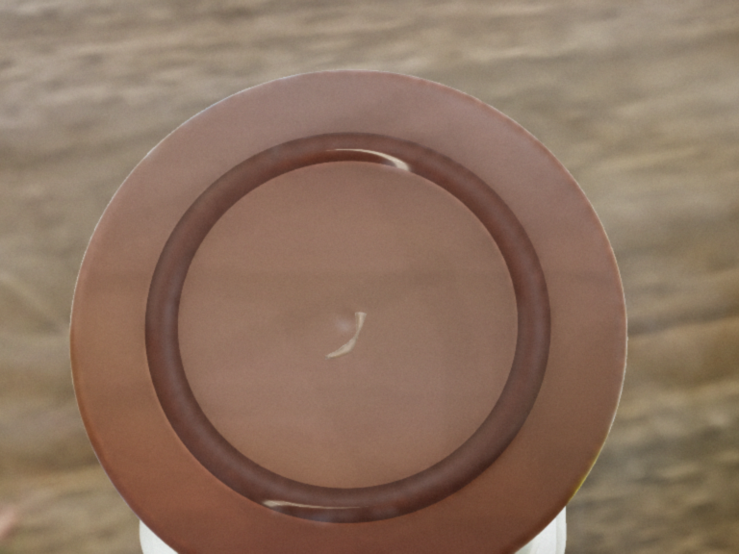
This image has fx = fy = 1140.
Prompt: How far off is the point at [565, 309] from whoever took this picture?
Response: Roughly 9.1 cm.

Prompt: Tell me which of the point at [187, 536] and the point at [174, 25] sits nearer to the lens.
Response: The point at [187, 536].

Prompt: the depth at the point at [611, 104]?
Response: Roughly 21.1 cm.

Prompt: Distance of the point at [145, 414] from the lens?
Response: Roughly 8.9 cm.

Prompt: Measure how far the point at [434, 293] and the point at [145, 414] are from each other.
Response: Roughly 2.5 cm.

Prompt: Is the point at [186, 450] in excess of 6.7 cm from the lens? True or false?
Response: True.

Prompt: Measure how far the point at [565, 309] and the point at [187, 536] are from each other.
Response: Roughly 3.4 cm.

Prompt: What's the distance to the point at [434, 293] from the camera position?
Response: Roughly 9.1 cm.

